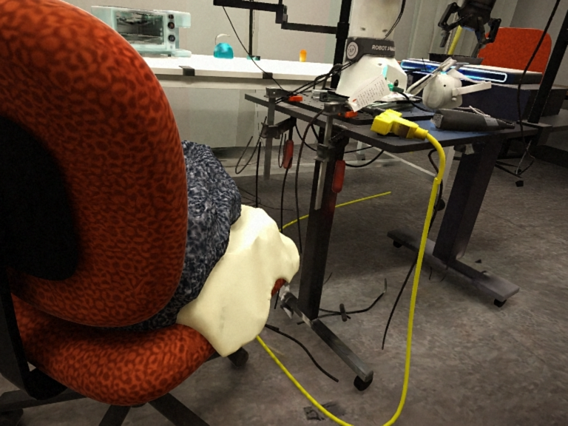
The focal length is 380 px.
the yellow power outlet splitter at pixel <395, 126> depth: 0.773 m
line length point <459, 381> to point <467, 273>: 0.540 m
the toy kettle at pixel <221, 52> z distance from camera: 2.156 m
